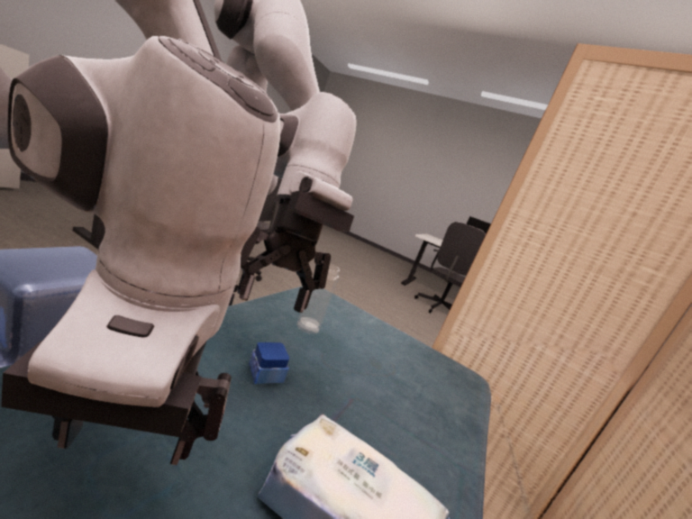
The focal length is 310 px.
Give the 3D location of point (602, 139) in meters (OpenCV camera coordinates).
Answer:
(0.683, -0.320, 0.830)

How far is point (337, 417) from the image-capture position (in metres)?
0.599

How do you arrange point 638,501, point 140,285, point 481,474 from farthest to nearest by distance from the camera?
point 638,501 → point 481,474 → point 140,285

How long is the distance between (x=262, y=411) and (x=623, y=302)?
94.4 cm

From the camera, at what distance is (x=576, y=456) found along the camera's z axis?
35.36 inches

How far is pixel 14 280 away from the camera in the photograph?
2.001 feet

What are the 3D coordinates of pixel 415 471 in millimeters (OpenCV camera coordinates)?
(122, 370, 543)

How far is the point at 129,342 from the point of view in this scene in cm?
16.9

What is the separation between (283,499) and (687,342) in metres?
0.954

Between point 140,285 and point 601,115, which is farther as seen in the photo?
point 601,115

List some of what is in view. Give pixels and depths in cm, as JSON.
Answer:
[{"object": "small blue block", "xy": [273, 356], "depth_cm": 61.8}]

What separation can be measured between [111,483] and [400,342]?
769 mm

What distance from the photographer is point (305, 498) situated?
35.4 centimetres

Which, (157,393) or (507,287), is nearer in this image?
(157,393)

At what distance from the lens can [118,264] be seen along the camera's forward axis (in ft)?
0.592

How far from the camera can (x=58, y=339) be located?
0.157 metres

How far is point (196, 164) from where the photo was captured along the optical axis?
159mm

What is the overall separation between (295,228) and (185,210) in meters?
0.283
